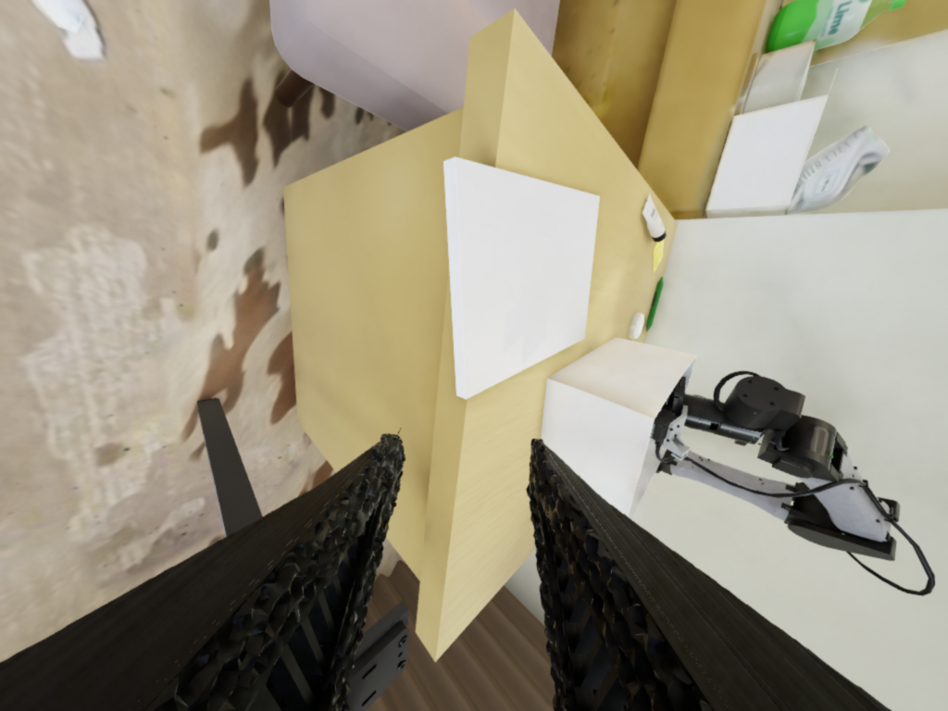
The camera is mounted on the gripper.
Q1. Am I, at my fingertips, closer than 11 cm to the white board at (526, 302)?
A1. No

Q2. How far must the end effector travel sideways and vertically to aim directly at the spot at pixel (485, 283) (centimeters)? Positive means right and down.
A2. [+0.9, -1.7]

Q3. how far till the fingertips are even with the spot at pixel (505, 480)
[centimeters]
A3. 23.0

Q4. left or right for the spot at pixel (505, 480)
A4. right

Q5. Estimate how far from the lens the spot at pixel (530, 136) is. [centimeters]
A5. 27.6

Q6. how much do i slide the jaws over and up or down so they're lined up on the spot at pixel (530, 136)
[centimeters] Positive means right and down.
A6. [+5.1, -14.5]

Q7. Hand frame: the spot at pixel (505, 480)'s up/down offset from the tool axis (centimeters)? Count down as positive.
A7. +28.1

